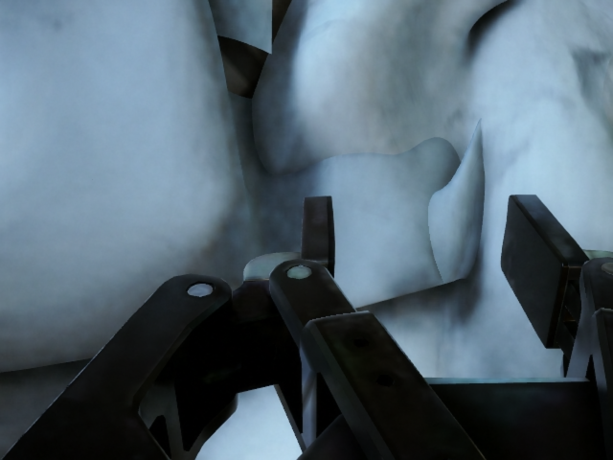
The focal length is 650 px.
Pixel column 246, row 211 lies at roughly 18.4 cm from the camera.
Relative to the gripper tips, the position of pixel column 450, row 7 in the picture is higher.
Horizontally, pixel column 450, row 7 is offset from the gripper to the right.
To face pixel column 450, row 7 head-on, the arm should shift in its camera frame up.
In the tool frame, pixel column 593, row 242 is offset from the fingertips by 6.2 cm right, 1.8 cm down and 2.6 cm forward.
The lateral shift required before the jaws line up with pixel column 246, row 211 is 4.5 cm left.
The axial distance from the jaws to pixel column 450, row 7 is 6.9 cm.
